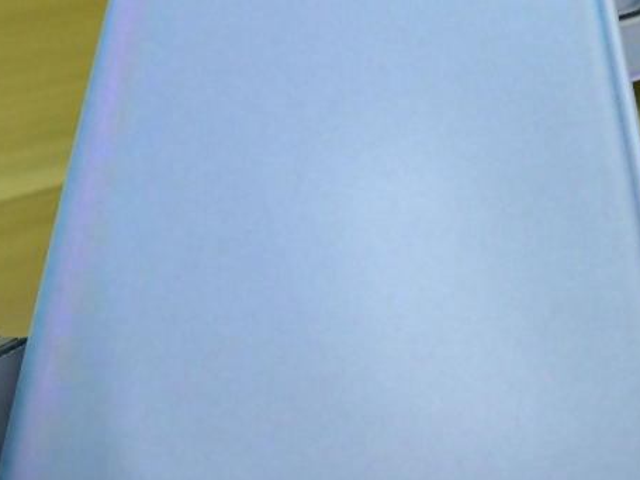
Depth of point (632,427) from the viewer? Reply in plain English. It's about 6.7 centimetres away.
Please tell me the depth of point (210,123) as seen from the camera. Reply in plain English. I'd say 8.5 centimetres.
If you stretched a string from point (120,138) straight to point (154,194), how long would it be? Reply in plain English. About 1.1 centimetres apart.
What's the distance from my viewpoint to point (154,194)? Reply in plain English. Roughly 8.1 centimetres from the viewpoint.
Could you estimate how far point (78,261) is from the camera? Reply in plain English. I'd estimate 7.8 centimetres.
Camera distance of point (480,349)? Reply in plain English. Maybe 7.1 centimetres.
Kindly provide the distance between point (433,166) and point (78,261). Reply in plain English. That's roughly 5.3 centimetres.
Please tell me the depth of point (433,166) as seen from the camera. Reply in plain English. Roughly 8.2 centimetres.
